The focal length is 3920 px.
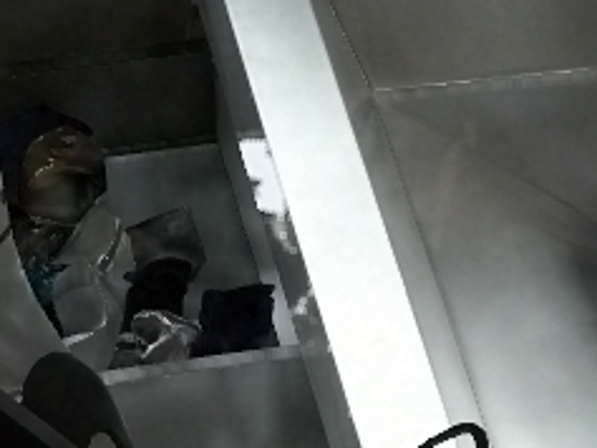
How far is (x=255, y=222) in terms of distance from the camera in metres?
2.527

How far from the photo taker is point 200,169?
8.573ft

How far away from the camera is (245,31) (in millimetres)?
2320

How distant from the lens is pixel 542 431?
2267 mm

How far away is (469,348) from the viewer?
7.583 feet

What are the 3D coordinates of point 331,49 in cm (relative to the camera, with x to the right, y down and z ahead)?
(2.0, -10.5, 234.3)

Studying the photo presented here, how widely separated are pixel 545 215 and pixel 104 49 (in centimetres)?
38.1

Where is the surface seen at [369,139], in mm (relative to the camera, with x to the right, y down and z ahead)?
(42, -50, 2328)

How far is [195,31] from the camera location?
261.2 centimetres

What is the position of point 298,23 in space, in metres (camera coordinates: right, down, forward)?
(0.000, -0.119, 2.327)

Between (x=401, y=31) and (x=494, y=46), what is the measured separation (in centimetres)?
6.2

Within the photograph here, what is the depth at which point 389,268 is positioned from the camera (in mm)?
2181

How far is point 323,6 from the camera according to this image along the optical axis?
2410mm

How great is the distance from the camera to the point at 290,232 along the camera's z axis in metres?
2.215
